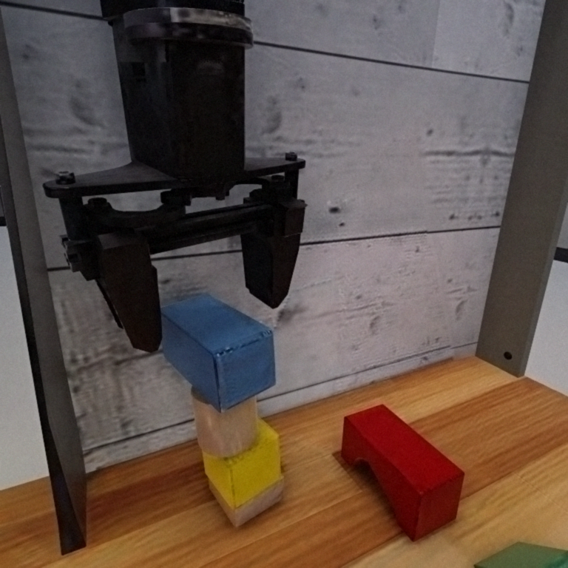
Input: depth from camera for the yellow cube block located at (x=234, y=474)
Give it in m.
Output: 0.17 metres
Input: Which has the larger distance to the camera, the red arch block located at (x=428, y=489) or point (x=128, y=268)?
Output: the red arch block located at (x=428, y=489)
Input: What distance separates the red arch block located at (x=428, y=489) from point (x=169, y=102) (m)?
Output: 0.19 metres
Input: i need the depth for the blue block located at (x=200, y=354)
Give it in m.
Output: 0.15 metres
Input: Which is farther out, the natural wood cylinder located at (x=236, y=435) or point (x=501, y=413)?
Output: point (x=501, y=413)
